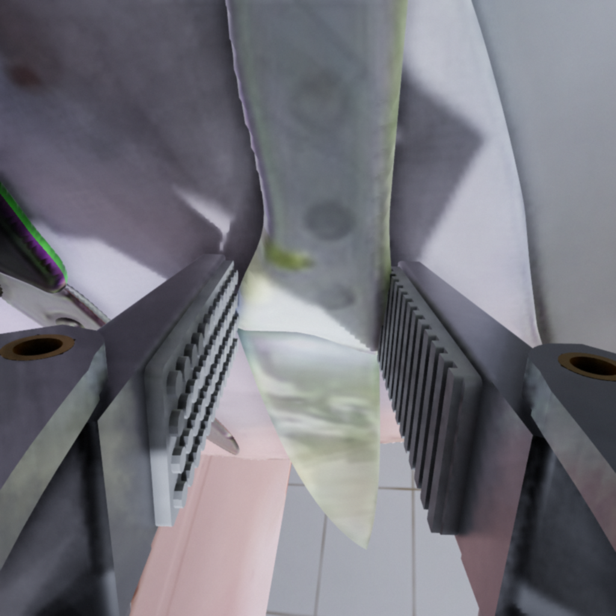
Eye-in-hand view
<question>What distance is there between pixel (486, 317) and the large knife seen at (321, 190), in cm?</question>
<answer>3.2 centimeters</answer>
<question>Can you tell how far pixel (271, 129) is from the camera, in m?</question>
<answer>0.070 meters</answer>
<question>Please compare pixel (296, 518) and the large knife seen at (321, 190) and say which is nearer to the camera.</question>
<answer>the large knife seen at (321, 190)</answer>
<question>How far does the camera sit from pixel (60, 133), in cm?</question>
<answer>9.7 centimeters</answer>
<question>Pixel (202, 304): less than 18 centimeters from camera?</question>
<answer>yes</answer>
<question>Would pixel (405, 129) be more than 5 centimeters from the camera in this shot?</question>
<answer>yes</answer>
